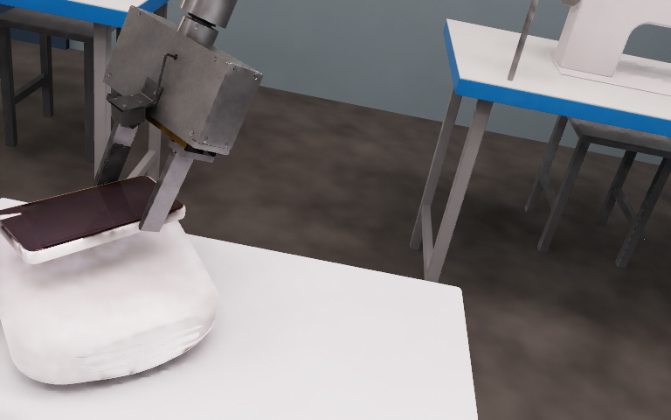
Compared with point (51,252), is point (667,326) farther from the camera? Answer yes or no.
yes
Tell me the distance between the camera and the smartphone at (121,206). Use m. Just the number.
0.67
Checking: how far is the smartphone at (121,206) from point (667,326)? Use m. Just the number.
2.00
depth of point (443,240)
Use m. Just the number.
1.76
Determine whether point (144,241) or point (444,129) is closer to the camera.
point (144,241)
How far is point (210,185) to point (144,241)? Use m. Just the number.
1.73
